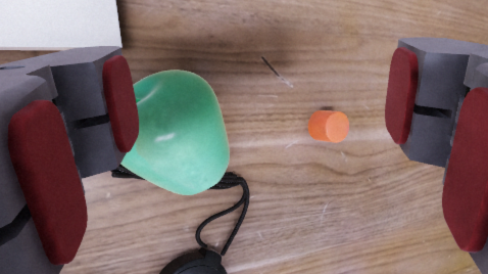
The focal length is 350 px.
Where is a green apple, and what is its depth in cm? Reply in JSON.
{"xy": [177, 127], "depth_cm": 18.6}
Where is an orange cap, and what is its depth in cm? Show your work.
Location: (330, 129)
Opposite edges: (308, 124), (349, 128)
Size in pixels = √((349 − 308)² + (128 − 124)²) = 41 px
Real size ≈ 3.5 cm
Distance from the camera = focal length × real size ÷ size in pixels = 350 × 3.5 ÷ 41 = 29.9 cm
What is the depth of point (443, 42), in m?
0.123
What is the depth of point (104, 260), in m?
0.247
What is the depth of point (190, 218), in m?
0.274
